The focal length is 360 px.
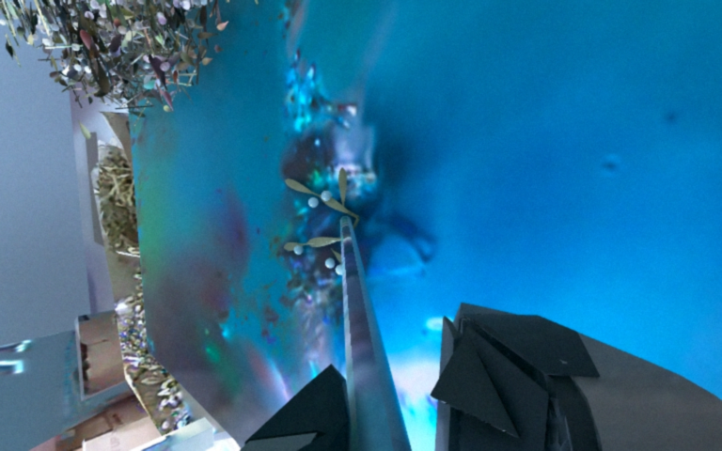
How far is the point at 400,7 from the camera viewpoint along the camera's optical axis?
0.280 m

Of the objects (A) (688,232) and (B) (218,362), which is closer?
(A) (688,232)

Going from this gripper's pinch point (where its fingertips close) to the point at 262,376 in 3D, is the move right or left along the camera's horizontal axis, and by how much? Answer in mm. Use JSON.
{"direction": "left", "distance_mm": 140}

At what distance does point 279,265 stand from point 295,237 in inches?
2.10

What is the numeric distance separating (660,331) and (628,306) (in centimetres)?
1.7

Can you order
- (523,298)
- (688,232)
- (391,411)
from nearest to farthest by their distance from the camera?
(391,411), (688,232), (523,298)

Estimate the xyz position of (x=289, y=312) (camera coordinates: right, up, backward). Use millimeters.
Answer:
(-87, -105, -437)

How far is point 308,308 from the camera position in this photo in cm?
40.6

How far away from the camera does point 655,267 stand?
181mm

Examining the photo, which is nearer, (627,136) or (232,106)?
(627,136)

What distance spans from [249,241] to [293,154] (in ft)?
0.521

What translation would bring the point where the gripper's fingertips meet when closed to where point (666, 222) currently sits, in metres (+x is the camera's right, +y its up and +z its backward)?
(0.145, 0.042, -0.097)

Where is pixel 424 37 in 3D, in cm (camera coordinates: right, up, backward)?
(4.7, 13.9, -26.7)

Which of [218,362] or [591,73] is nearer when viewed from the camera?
[591,73]

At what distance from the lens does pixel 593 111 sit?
0.195 meters

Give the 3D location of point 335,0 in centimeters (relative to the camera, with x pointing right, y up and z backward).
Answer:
(-2.4, 20.7, -33.2)

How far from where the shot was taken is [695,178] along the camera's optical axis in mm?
168

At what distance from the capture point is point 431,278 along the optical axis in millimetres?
281

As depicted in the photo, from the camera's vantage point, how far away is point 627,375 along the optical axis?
40mm

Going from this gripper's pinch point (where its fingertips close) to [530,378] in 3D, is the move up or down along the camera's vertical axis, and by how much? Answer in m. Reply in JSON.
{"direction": "up", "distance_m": 0.022}

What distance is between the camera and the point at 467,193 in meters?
0.253

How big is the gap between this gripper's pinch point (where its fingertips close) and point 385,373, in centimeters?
0.7

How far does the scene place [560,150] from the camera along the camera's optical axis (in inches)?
8.18

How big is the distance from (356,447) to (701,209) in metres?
0.195

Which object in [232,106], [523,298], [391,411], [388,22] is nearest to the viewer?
[391,411]

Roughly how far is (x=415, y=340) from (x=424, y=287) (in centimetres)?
4.7

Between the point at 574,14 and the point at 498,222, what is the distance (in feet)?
0.403
